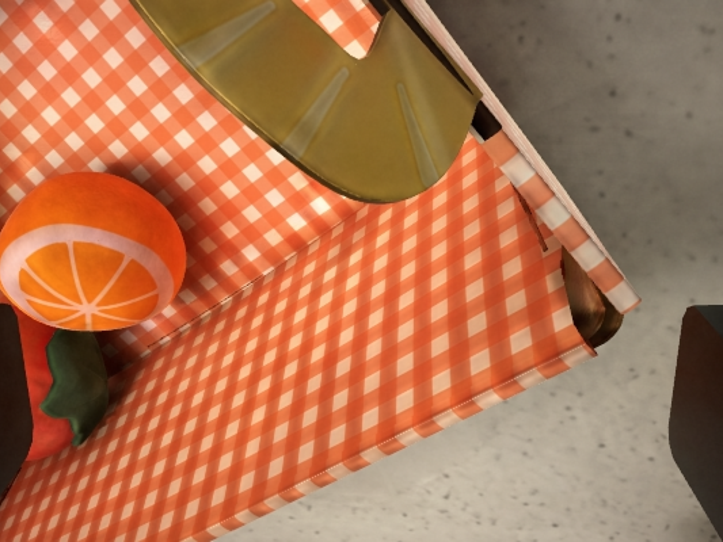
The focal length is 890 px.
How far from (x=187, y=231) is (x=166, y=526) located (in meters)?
0.10

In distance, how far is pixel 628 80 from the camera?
0.788ft

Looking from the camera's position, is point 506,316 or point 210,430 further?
point 210,430

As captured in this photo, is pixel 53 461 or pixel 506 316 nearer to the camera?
pixel 506 316

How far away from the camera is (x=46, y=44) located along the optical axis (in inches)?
10.56

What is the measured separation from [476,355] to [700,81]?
10.6 cm

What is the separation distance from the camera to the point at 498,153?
15.8cm

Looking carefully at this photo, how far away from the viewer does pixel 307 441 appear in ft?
0.71

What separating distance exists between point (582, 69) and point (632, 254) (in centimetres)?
5.9

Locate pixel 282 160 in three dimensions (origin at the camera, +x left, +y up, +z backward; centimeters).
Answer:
(2.4, 3.4, -27.0)

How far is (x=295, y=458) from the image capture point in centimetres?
21.5

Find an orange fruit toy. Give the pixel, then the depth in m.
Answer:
(65, 245), 0.251 m

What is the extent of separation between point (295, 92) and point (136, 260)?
0.459ft

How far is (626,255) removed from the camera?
0.27 metres

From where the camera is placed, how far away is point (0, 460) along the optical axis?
0.11m

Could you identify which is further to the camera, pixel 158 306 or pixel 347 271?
pixel 158 306

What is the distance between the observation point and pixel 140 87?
26.8 centimetres

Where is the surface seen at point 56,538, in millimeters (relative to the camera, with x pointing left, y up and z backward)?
(95, -84, -277)
